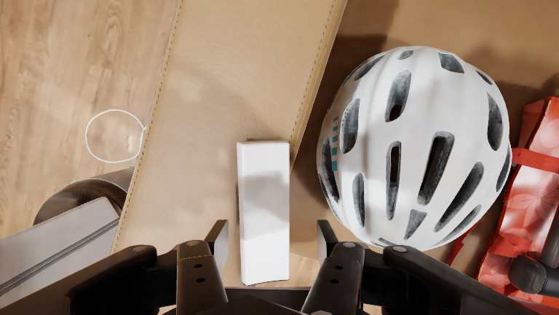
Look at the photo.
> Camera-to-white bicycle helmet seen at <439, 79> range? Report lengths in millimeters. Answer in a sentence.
The z-distance from the camera to the white bicycle helmet seen at <439, 79> is 297 mm.
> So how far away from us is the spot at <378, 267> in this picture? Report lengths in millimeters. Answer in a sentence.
The spot at <378, 267> is at a depth of 110 mm.
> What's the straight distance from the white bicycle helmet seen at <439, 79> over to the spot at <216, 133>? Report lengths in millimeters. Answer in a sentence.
The distance of the white bicycle helmet seen at <439, 79> from the spot at <216, 133> is about 236 mm.
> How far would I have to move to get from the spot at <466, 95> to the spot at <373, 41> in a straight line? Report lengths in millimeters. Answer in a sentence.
As the crow flies, the spot at <466, 95> to the spot at <373, 41> is 165 mm.
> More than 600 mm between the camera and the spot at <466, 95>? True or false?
false
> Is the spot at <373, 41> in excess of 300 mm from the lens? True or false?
true
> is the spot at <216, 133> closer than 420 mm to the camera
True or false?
true
